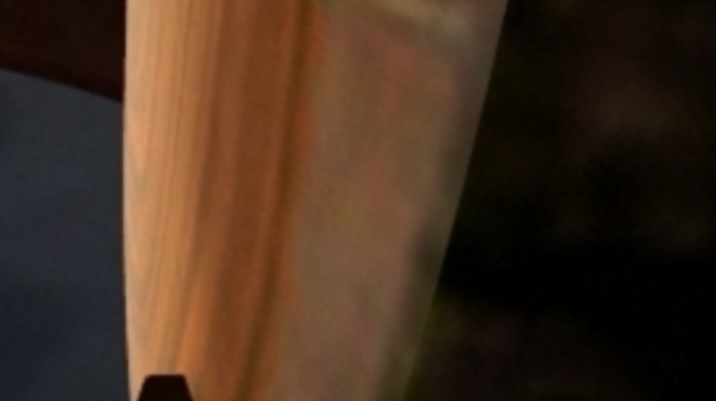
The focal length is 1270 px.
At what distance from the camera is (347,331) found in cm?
9.3

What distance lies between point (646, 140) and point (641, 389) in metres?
0.02

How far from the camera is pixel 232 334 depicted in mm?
121

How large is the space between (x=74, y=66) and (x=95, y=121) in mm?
448

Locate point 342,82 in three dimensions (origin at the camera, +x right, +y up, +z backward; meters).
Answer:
(-0.001, 0.008, -0.088)

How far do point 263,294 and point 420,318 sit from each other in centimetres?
2.7

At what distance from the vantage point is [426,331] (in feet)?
0.28

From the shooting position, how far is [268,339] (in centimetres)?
10.8

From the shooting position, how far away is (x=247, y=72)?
0.11 metres

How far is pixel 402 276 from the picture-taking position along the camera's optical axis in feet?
0.28

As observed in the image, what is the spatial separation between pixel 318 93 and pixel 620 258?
0.03m

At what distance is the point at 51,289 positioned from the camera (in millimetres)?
857

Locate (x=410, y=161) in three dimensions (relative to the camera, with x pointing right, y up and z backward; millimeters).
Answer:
(3, 3, -82)

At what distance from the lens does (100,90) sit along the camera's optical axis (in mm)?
498

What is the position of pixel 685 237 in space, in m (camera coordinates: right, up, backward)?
(0.019, -0.002, -0.076)

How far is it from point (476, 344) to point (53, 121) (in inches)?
34.46

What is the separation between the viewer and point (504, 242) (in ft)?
0.26
